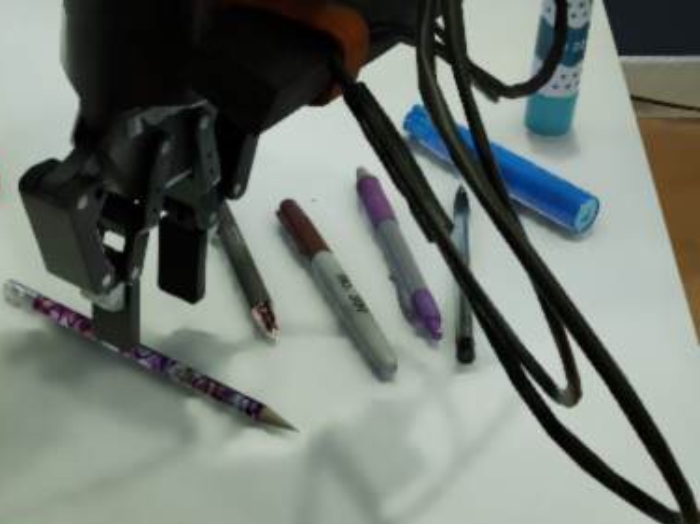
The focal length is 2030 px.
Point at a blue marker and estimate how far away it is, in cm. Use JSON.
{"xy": [534, 193], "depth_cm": 101.4}
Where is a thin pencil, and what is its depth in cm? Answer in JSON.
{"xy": [267, 413], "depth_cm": 87.2}
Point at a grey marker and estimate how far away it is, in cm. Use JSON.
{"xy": [374, 336], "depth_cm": 91.3}
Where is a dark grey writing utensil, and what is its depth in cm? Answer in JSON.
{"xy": [249, 267], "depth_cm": 95.4}
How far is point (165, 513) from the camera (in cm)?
82.7
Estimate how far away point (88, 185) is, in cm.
79.3
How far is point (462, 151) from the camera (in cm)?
53.1
